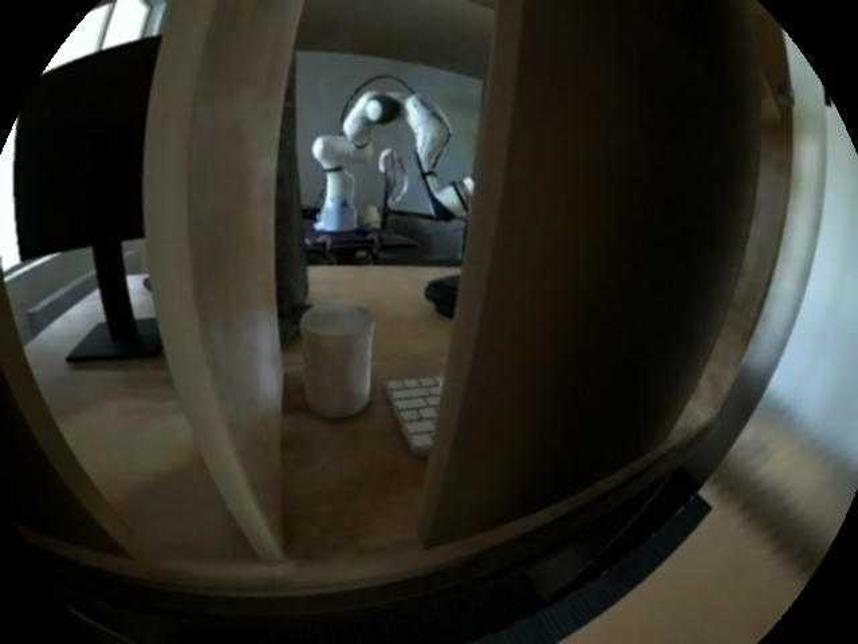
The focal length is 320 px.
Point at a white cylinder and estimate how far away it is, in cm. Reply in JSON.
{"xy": [342, 362], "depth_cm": 26.7}
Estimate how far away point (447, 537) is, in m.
0.178
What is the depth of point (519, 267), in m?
0.106
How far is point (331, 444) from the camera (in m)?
0.259
